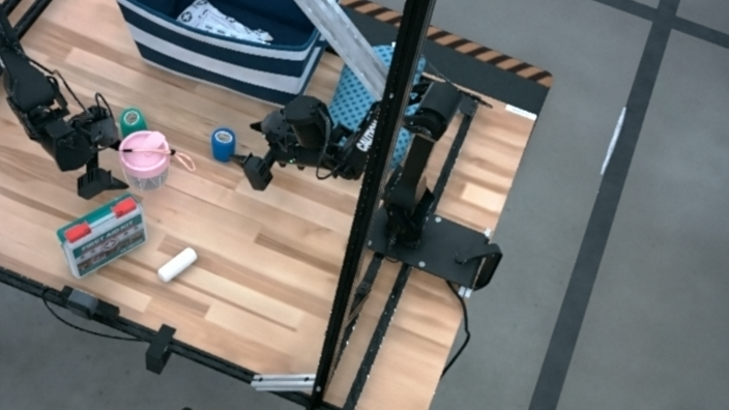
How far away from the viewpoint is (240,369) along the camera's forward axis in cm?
161.2

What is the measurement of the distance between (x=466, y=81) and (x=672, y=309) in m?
0.976

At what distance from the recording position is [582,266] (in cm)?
278.6

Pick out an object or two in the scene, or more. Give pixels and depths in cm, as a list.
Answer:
- white bandage roll (190, 258): 168.5 cm
- blue bandage roll (222, 135): 180.7 cm
- pink lidded clear jar (154, 164): 171.1 cm

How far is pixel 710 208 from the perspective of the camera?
295.9 cm

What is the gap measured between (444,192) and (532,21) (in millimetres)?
1625

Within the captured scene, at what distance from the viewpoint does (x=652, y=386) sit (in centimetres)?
260.8

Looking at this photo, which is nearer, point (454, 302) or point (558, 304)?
point (454, 302)

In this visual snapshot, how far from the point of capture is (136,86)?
1902mm

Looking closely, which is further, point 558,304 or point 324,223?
point 558,304

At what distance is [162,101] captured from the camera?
1889 mm

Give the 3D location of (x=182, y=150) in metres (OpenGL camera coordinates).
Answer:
(-0.356, 0.106, -1.833)

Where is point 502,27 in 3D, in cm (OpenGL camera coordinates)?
(48.1, 61.8, -326.3)

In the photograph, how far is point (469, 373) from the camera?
2562mm

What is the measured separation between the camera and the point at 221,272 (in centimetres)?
170.4

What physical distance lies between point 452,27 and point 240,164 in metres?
1.675

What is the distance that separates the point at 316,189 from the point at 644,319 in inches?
52.15

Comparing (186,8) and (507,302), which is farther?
(507,302)
